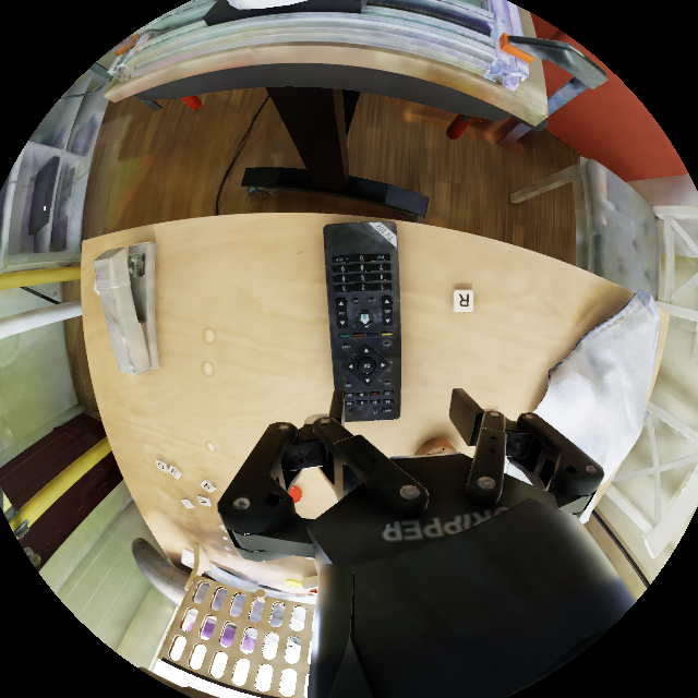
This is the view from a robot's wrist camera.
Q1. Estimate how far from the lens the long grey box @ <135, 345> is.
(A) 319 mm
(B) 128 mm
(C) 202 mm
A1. C

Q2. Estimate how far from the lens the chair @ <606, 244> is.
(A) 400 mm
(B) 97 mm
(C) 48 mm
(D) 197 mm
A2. A

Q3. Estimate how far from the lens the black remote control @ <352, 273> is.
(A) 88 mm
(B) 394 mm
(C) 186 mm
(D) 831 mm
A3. C

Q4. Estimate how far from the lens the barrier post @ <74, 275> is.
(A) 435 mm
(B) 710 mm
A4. B

